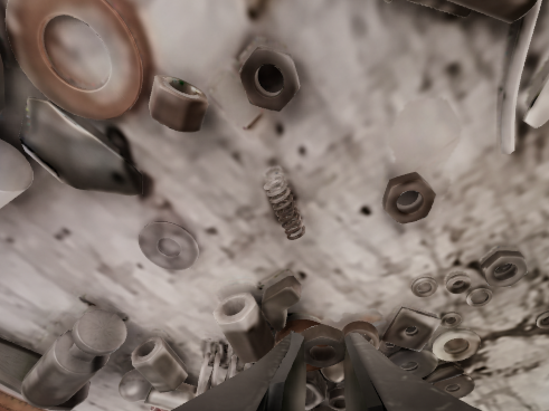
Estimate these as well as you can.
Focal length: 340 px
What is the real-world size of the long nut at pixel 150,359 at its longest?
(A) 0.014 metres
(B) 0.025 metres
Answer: (B)
